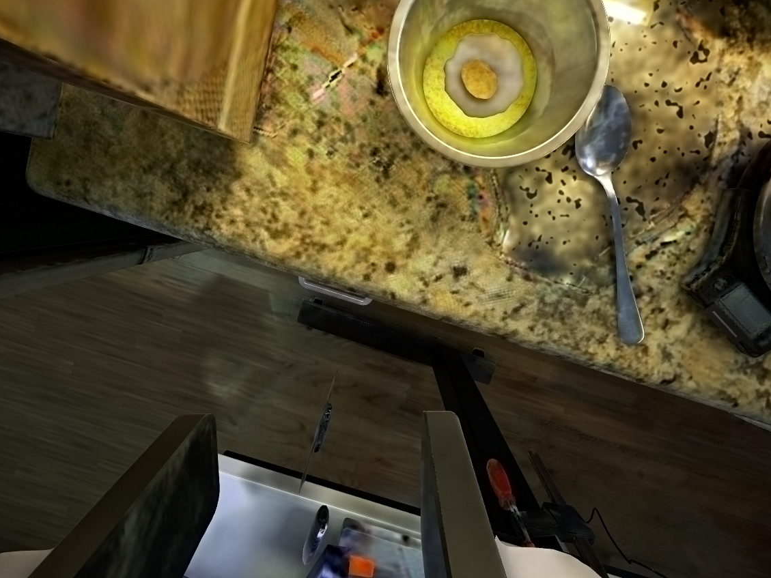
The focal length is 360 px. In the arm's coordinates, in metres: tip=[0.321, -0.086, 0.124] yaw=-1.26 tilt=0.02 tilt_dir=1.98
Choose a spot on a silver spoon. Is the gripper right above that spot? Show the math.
Silver spoon: at (612, 118)
Where the gripper would land: (369, 268)
Gap right in the image ≈ 0.181 m
Gap up in the image ≈ 0.115 m
Image right, in the arm's axes = (cos(yaw), sin(yaw)) = (cos(-1.26), sin(-1.26)) = (0.306, -0.952)
Image up, in the arm's axes = (-sin(yaw), cos(yaw)) = (0.952, 0.306)
Move = gap right × image right + gap up × image up = 0.181 × (0.306, -0.952) + 0.115 × (0.952, 0.306) = (0.165, -0.137) m
New position = tip + move = (0.321, -0.086) + (0.165, -0.137) = (0.486, -0.223) m
Distance to move = √(0.165² + (-0.137)²) = 0.214 m
Lined up (within 0.02 m)? 0.214 ≥ 0.02, so no
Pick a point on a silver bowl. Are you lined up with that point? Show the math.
Silver bowl: at (523, 1)
Where the gripper would land: (369, 268)
Gap right in the image ≈ 0.107 m
Gap up in the image ≈ 0.190 m
Image right, in the arm's axes = (cos(yaw), sin(yaw)) = (cos(-1.26), sin(-1.26)) = (0.306, -0.952)
Image up, in the arm's axes = (-sin(yaw), cos(yaw)) = (0.952, 0.306)
Move = gap right × image right + gap up × image up = 0.107 × (0.306, -0.952) + 0.190 × (0.952, 0.306) = (0.214, -0.044) m
New position = tip + move = (0.321, -0.086) + (0.214, -0.044) = (0.535, -0.130) m
Distance to move = √(0.214² + (-0.044)²) = 0.218 m
Lined up (within 0.02 m)? 0.218 ≥ 0.02, so no
